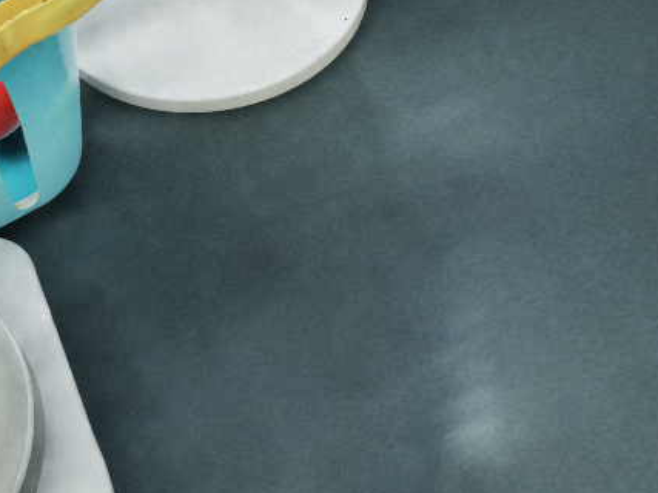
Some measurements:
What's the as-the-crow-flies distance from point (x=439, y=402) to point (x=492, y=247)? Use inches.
Approx. 2.6in.
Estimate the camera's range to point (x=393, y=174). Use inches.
Approx. 15.9in.
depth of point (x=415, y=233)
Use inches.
Approx. 15.3in.
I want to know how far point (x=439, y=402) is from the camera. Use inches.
Approx. 13.7in.
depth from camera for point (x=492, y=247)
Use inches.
Approx. 15.1in.
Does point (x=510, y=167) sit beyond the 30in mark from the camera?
No.
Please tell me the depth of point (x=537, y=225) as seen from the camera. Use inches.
Approx. 15.2in.
